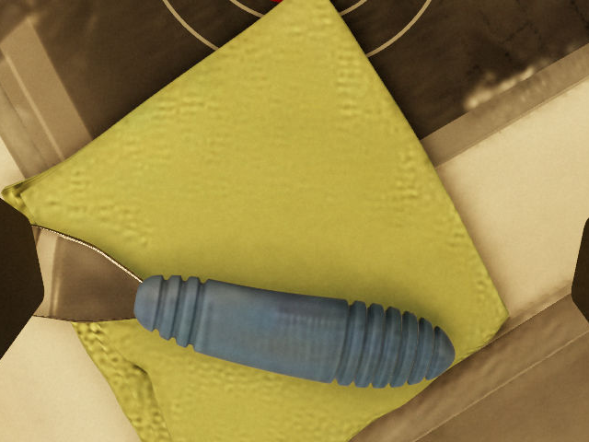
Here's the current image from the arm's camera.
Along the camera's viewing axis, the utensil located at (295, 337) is 15.2 cm out.
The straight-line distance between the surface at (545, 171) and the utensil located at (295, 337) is 9.0 cm.
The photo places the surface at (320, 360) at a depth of 15.3 cm.
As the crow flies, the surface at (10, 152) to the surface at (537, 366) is 20.5 cm.
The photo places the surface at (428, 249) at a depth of 16.9 cm.
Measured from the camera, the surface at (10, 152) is 17.5 cm away.
